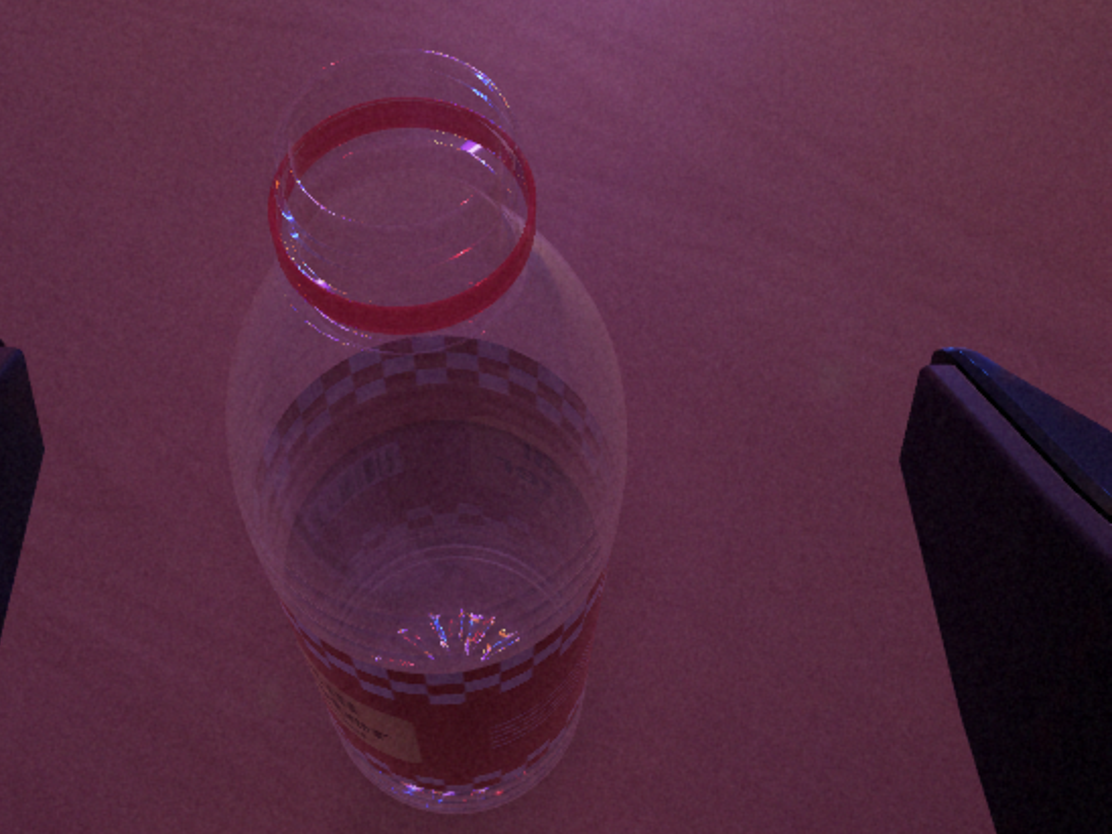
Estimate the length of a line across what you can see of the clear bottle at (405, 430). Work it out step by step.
Actual size ≈ 5.7 cm
Opposite edges: (225, 430), (627, 430)
Apparent size = 627 - 225 = 402 px
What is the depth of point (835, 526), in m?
0.35
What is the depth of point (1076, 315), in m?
0.38
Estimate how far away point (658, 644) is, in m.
0.34
